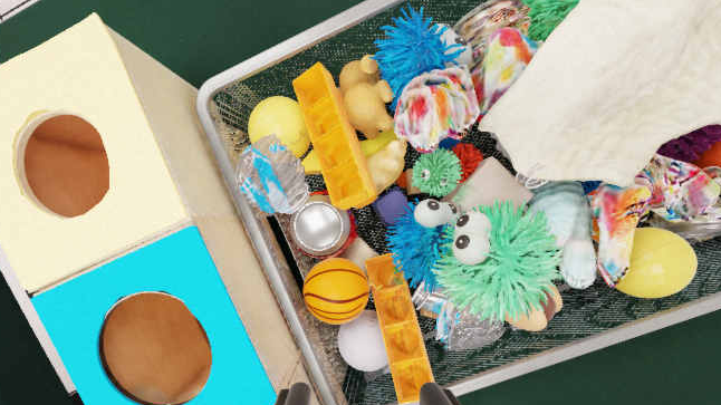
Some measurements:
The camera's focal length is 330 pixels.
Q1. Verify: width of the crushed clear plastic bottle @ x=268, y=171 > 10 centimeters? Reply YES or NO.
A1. NO.

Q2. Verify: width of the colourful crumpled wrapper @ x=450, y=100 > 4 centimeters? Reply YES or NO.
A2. YES.

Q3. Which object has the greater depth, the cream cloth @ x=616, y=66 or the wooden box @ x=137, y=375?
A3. The wooden box.

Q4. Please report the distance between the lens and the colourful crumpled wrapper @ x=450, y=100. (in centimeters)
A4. 24.2 centimeters.

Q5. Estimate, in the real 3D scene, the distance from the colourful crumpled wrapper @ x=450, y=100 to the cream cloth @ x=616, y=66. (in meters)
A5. 0.110 meters.

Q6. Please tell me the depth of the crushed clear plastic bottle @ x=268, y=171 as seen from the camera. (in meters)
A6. 0.268 meters.

